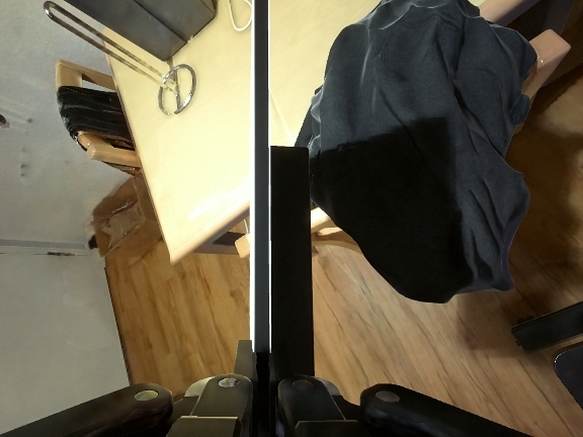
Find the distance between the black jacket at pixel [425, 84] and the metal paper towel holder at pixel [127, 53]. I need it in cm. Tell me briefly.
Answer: 64.2 cm
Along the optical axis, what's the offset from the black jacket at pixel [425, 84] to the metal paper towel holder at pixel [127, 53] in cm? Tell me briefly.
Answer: Something like 34.4 cm.
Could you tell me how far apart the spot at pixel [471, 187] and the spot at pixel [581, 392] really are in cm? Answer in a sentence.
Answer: They're about 33.0 cm apart.
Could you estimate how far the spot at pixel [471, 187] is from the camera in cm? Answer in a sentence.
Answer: I'd say 28.1 cm.
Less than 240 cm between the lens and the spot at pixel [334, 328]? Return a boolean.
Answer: True
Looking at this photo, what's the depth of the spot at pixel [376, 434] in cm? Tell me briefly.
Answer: Depth: 6.8 cm.
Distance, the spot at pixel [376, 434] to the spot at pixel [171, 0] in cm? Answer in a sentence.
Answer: It comes to 85.3 cm.
